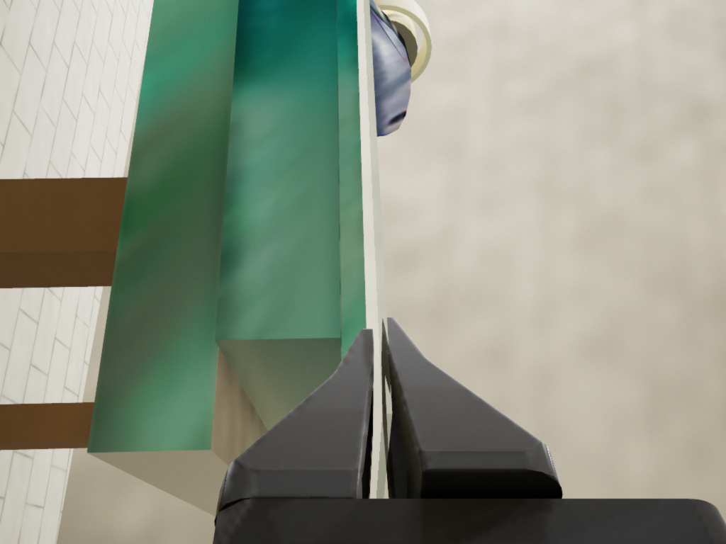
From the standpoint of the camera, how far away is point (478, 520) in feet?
0.294

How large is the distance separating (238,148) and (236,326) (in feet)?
0.264

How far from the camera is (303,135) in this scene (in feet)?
0.937

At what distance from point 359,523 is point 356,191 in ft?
0.603

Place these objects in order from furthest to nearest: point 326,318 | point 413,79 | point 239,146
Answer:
1. point 413,79
2. point 239,146
3. point 326,318

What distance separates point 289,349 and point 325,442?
0.513 ft

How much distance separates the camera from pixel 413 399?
0.114m

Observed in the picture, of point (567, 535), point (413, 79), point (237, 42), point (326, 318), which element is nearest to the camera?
point (567, 535)

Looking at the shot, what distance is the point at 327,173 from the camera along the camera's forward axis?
278 mm

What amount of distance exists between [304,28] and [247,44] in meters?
0.028

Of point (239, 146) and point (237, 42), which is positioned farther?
point (237, 42)

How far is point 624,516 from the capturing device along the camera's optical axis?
0.295 feet

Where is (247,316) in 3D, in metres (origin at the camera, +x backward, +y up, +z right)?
(-0.251, -0.017, -0.043)

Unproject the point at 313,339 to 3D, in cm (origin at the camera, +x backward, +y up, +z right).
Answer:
(-24.9, -2.5, -1.9)

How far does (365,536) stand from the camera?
8.8 centimetres

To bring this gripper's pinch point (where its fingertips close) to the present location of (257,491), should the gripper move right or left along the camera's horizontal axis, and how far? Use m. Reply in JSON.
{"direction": "left", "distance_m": 0.018}

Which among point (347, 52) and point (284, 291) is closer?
point (284, 291)

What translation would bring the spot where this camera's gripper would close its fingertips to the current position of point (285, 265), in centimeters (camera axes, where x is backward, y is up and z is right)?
(-8.8, 2.1, -3.4)

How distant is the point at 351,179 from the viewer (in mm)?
263

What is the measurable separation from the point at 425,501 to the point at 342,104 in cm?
21.4

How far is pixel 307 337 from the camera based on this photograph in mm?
248

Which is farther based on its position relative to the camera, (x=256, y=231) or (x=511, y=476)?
(x=256, y=231)

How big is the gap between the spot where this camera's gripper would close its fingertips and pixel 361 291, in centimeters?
7.3

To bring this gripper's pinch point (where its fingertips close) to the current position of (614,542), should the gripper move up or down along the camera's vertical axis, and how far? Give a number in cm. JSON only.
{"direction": "down", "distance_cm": 1.7}

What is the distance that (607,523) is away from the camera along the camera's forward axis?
89 millimetres

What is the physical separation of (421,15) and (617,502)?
1.705 ft

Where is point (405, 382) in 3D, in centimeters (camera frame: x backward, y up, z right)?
(-12.2, -2.0, 0.8)
